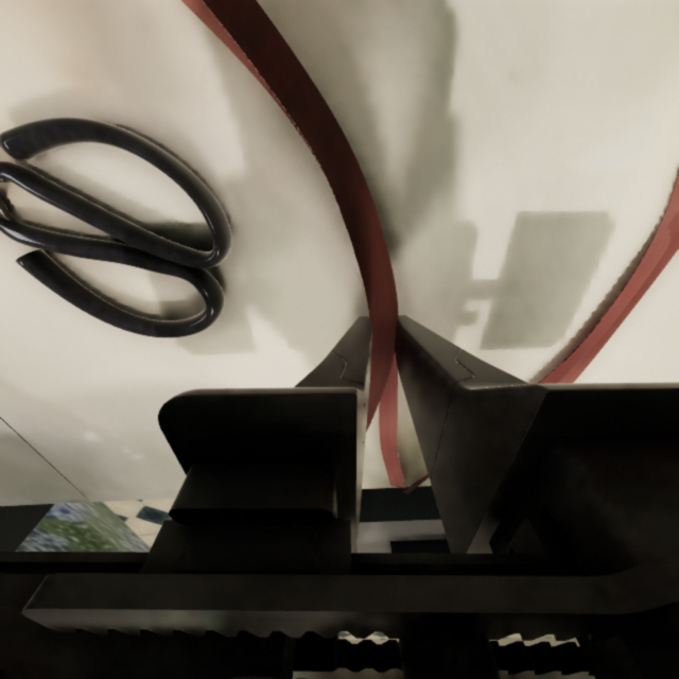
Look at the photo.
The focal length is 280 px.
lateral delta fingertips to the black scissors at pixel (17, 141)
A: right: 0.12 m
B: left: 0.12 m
B
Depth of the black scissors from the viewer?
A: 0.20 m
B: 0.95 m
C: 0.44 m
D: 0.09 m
D
